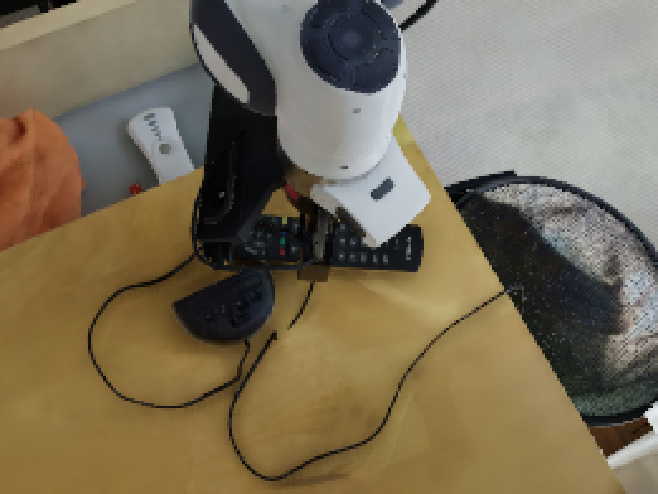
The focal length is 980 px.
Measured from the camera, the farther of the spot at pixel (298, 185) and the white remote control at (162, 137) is the white remote control at (162, 137).
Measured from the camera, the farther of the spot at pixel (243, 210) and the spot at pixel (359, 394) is the spot at pixel (359, 394).
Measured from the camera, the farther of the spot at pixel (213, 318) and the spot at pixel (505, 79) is the spot at pixel (505, 79).
